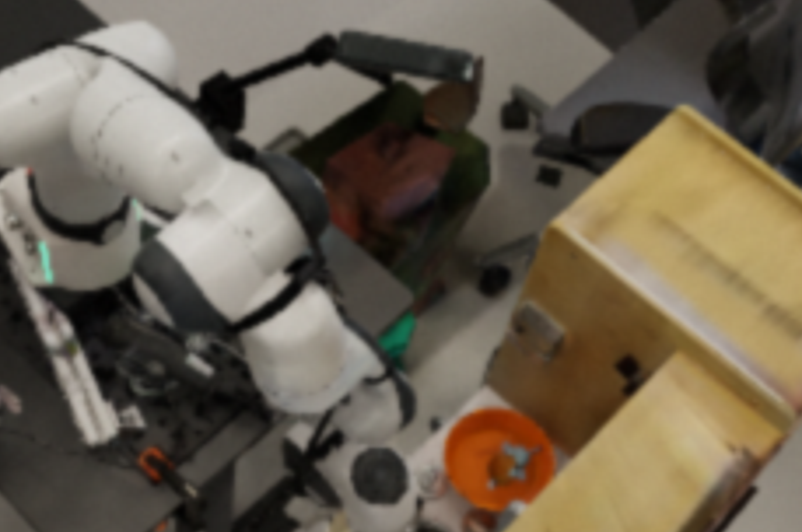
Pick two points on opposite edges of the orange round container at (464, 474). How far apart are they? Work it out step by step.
Physical span ≈ 15.0 cm
Edges: (462, 494), (535, 421)
Span in the image = √((535 - 462)² + (494 - 421)²) = 103 px
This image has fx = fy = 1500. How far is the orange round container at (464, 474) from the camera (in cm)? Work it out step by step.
Depth = focal length · physical span / span in the image = 1500 · 15.0 / 103 = 218.4 cm
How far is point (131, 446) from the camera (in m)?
1.929
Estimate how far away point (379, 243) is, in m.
2.668
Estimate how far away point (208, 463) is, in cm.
194.1
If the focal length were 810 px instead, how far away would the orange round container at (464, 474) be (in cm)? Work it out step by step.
Depth = focal length · physical span / span in the image = 810 · 15.0 / 103 = 118.0 cm
